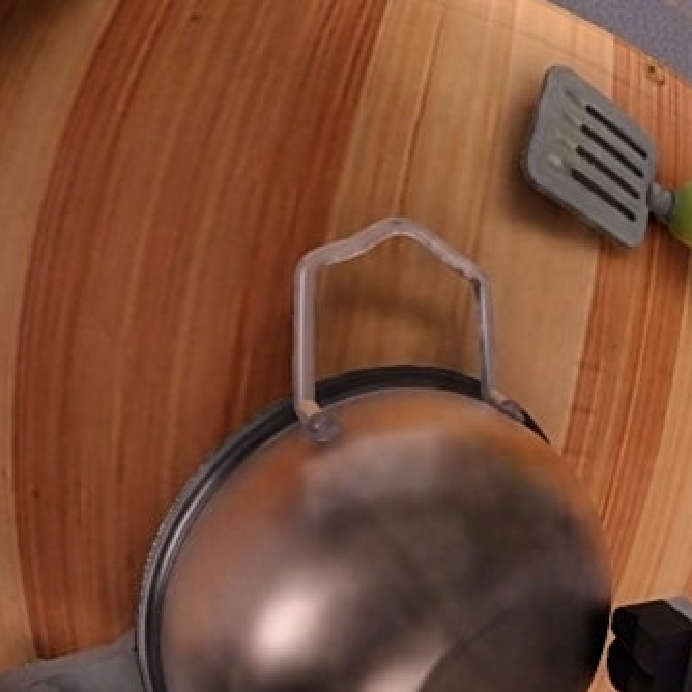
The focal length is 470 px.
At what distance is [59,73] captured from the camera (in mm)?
83

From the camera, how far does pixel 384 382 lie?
3.02 inches

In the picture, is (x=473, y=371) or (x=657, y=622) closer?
(x=657, y=622)

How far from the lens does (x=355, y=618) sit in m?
0.046

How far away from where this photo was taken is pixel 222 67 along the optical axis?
8.8 cm

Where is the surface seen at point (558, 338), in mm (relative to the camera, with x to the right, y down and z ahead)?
(46, -3, 97)

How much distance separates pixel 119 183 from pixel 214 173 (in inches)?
0.77

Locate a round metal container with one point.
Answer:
(349, 502)

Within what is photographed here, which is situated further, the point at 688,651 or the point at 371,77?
the point at 371,77

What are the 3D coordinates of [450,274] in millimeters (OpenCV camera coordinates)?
(21, -15, 94)

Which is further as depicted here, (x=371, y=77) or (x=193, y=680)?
(x=371, y=77)

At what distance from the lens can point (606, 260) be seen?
0.099 metres

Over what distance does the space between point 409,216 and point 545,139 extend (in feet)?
0.108

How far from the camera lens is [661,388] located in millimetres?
102

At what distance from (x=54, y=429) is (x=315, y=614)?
2.70 inches

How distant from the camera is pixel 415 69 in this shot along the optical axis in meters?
0.093

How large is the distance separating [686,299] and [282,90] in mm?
110

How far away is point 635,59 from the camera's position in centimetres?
10.1
